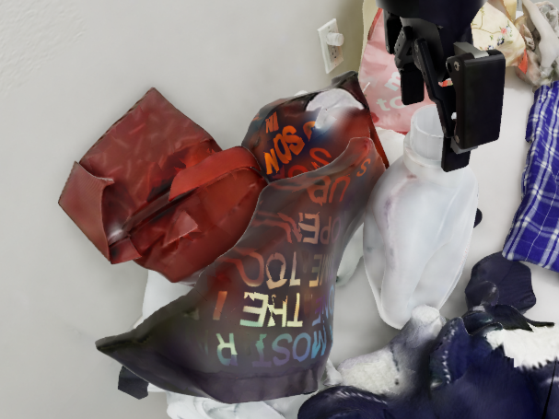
[request] What distance separates pixel (556, 75) from pixel (345, 29)?
[1] 1468 mm
[2] 894 mm
[3] 332 mm
[4] 545 mm
[reply] 4
[request] I need the actual distance from pixel (290, 313) to pixel (304, 357), not the on-screen one.
[1] 50 mm
[2] 105 mm
[reply] 1
[request] Need depth of pixel (304, 357) from the camera.
[1] 64 mm
[2] 613 mm
[3] 289 mm
[4] 136 mm
[reply] 3
[request] Does pixel (290, 313) fall at a range of less than 600 mm from the camera?
[1] Yes
[2] No
[reply] 1
[request] Between pixel (345, 29) and pixel (529, 143), which is further from where the shot was taken?
[1] pixel (345, 29)
[2] pixel (529, 143)
[reply] 1
[request] Please tell me whether pixel (343, 85) or pixel (499, 61) is farther from the camera.
[1] pixel (343, 85)
[2] pixel (499, 61)
[reply] 1
[request] What is the distance between the camera and pixel (556, 75)?
[1] 315 mm
[2] 546 mm
[3] 182 mm
[4] 946 mm
[reply] 2
